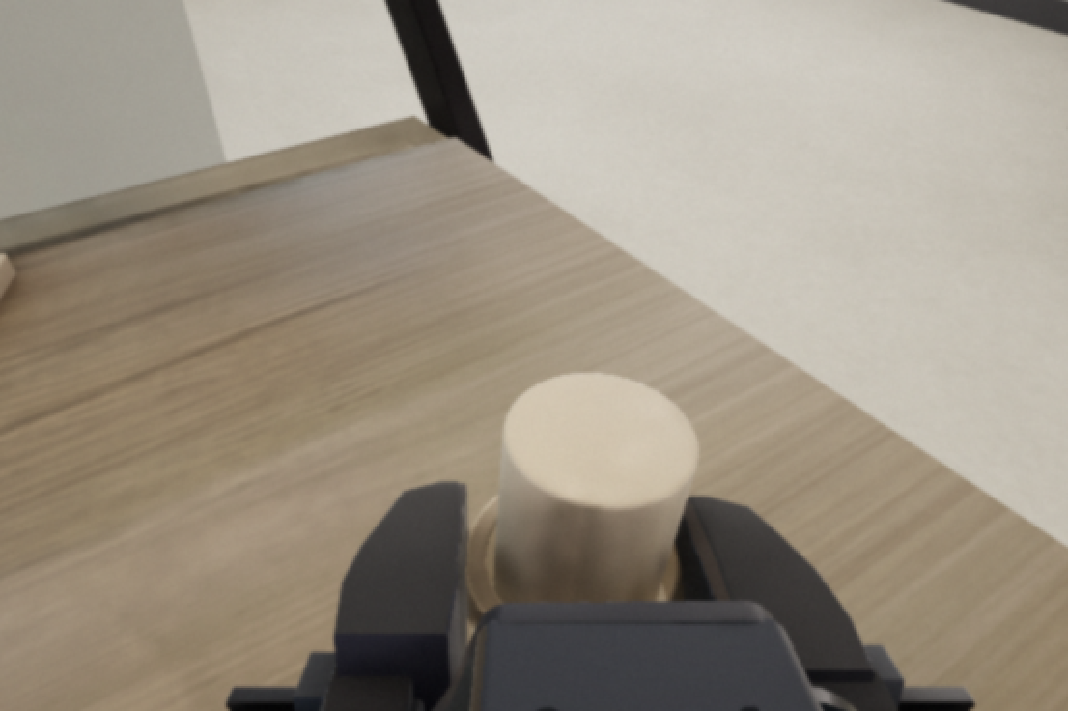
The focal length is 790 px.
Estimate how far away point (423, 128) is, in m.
0.430
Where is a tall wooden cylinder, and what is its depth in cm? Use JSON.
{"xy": [561, 512], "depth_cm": 11.1}
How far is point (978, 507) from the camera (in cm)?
22.9
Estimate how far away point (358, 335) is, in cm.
28.9
